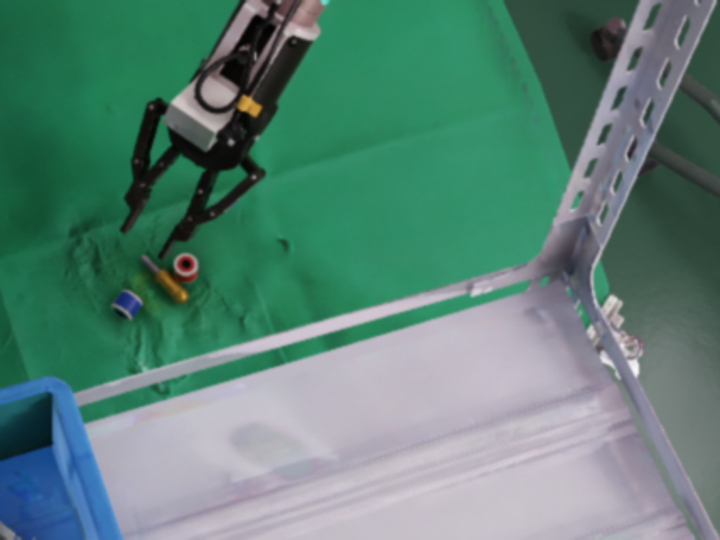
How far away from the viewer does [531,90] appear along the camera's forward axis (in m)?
1.964

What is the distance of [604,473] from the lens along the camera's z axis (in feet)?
4.980

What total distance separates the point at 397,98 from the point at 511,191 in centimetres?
14.4

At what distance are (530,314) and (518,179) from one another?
0.354 metres

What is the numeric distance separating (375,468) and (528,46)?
5.263 feet

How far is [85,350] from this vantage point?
181.8cm

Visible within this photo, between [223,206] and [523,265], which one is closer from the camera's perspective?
[523,265]

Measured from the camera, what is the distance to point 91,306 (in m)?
1.834

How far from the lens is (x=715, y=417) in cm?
281.8

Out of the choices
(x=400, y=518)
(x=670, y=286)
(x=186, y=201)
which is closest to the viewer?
(x=400, y=518)

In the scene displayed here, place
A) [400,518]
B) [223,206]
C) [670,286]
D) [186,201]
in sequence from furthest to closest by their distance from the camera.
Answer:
[670,286], [186,201], [223,206], [400,518]

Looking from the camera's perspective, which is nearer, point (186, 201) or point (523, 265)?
point (523, 265)

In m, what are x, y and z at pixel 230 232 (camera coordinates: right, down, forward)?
(-0.121, -0.035, 1.876)

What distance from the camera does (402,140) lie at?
1.929 metres

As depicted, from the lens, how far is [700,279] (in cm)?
289.8

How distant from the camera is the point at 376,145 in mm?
1924

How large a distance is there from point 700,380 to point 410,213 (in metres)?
1.053

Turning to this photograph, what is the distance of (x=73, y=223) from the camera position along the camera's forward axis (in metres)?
1.864

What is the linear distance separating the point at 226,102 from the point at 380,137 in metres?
0.289

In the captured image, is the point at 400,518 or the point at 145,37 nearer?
the point at 400,518

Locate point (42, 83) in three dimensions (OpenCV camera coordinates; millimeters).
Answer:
(-303, -178, 1916)

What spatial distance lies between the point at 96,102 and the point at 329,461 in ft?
1.805

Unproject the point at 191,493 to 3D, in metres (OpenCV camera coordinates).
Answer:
(-0.126, 0.166, 1.498)
